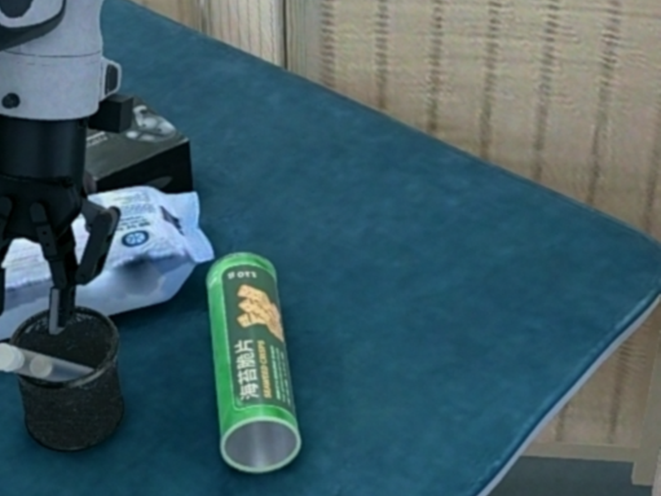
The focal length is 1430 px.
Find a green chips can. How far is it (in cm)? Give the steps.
Pixel: (242, 359)
Endpoints: (212, 344), (284, 337)
Apparent span = sqrt((284 - 212)^2 + (344 - 337)^2) = 72 px
Actual span: about 6.2 cm
Depth = focal length * actual span / apparent span = 1430 * 6.2 / 72 = 123.1 cm
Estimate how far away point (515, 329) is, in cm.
128.9
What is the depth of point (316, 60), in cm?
168.7
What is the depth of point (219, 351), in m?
1.214
